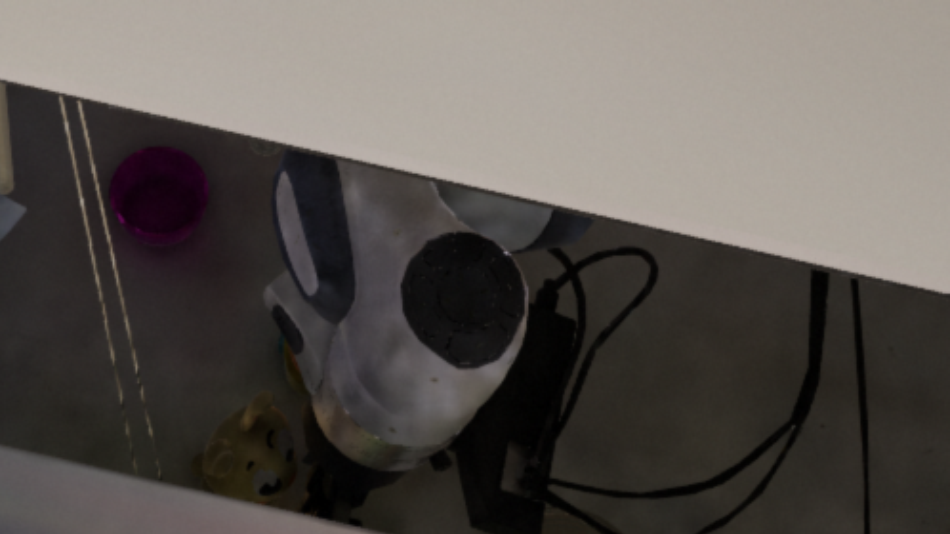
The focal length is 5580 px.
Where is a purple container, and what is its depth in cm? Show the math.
Pixel: (147, 180)
Edge pixels: (158, 147), (158, 246)
Apparent size = 246 − 147 = 99 px
Physical size ≈ 6.2 cm
Depth = focal length × physical size ÷ apparent size = 5580 × 6.2 ÷ 99 = 349.5 cm
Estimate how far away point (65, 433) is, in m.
3.304
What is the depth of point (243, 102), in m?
2.049
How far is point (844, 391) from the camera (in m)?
3.302
